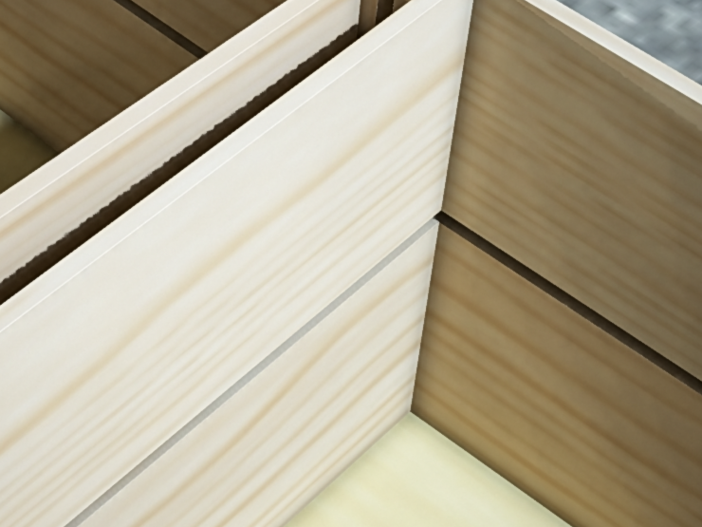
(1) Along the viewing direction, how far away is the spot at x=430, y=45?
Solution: 666 millimetres
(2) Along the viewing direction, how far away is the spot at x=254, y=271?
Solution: 654 millimetres
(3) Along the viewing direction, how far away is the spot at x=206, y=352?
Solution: 658 millimetres
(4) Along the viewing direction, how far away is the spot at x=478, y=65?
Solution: 689 millimetres
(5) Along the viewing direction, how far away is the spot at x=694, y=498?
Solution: 740 millimetres
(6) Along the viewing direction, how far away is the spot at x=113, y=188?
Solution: 617 millimetres
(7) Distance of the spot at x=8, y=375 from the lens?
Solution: 568 millimetres
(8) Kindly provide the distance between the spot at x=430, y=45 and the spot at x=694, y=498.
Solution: 194 millimetres
